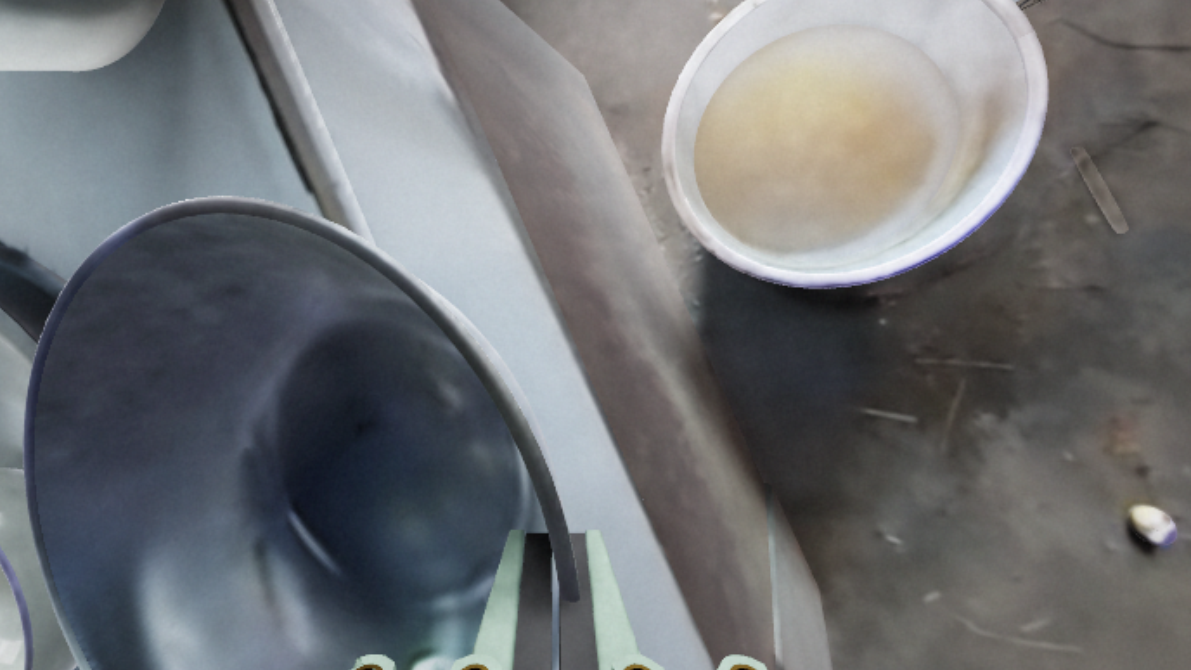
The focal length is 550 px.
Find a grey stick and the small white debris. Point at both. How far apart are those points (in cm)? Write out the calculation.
Grey stick: pixel (1089, 179), depth ~ 72.3 cm
Small white debris: pixel (1145, 523), depth ~ 73.4 cm
Gap across the image ~ 46.6 cm
Depth gap = 73.4 - 72.3 = 1.1 cm
Straight-line distance = sqrt(gap across the image**2 + depth gap**2) = sqrt(46.6**2 + 1.1**2) = 46.6 cm
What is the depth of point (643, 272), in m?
0.728
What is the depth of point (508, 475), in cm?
20.5
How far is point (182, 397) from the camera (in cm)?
22.9
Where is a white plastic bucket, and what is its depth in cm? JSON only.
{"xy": [762, 165], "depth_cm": 67.6}
